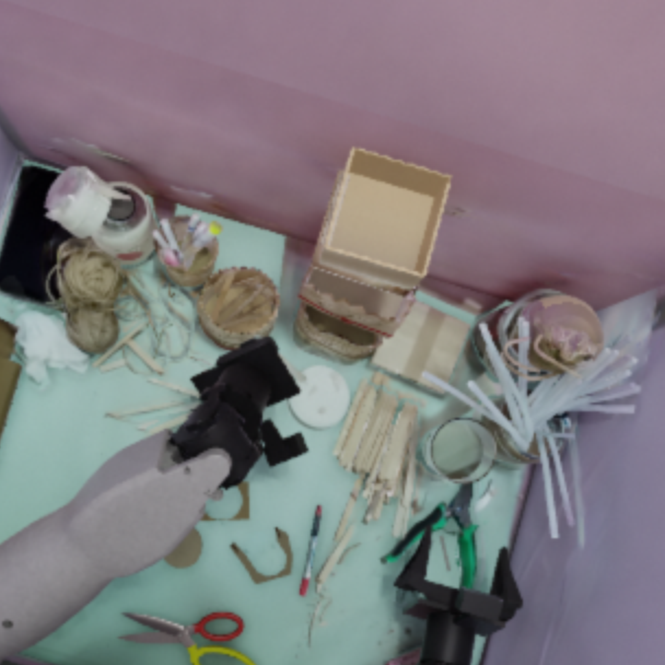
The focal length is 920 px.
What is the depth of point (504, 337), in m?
1.112
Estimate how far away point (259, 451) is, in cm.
89.7
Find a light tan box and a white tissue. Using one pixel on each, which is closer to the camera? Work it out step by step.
Light tan box: at (388, 200), depth ≈ 90.9 cm
White tissue: at (38, 353), depth ≈ 119.8 cm
Comparison: 90.9 < 119.8
Answer: light tan box
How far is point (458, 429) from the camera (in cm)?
118.2
